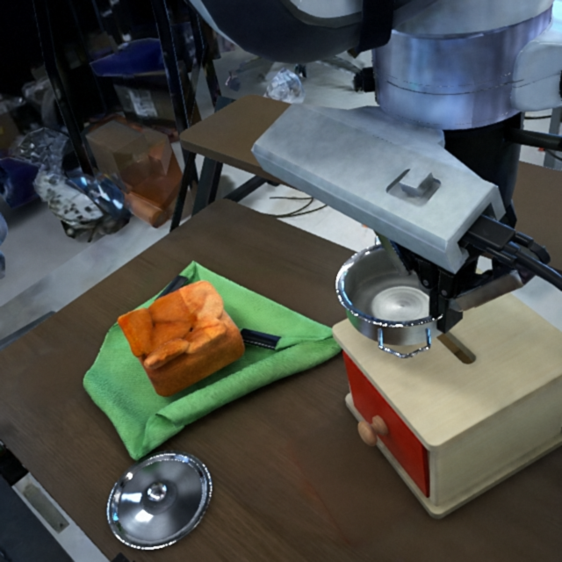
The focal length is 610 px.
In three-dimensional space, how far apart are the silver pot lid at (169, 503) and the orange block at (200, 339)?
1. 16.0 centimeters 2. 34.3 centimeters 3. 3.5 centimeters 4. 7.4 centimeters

1

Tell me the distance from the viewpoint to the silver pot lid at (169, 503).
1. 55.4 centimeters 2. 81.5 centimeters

1

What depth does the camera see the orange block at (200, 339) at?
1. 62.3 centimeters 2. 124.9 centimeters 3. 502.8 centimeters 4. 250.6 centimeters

1

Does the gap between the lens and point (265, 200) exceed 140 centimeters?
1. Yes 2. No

1

